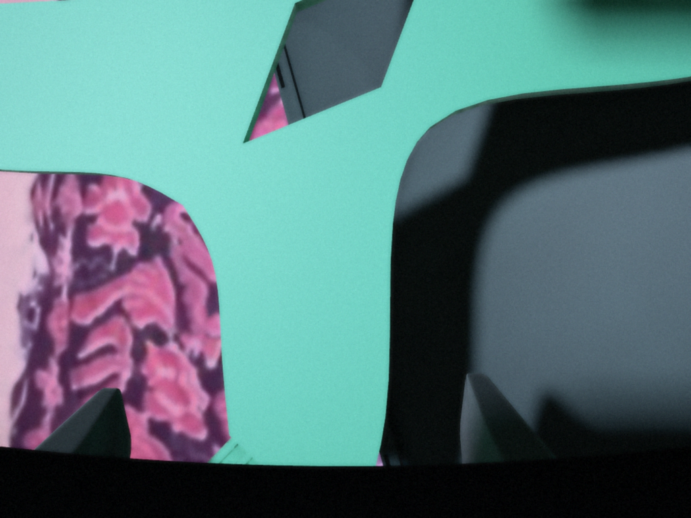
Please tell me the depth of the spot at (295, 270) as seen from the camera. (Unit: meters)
About 0.146 m.
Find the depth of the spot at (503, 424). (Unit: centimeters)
Maybe 11.6 cm.
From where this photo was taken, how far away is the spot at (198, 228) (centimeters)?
It's about 14.5 cm away.
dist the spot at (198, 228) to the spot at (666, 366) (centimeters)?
That's roughly 11.4 cm.
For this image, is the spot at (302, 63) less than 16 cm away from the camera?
No
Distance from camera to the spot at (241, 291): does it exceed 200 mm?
No
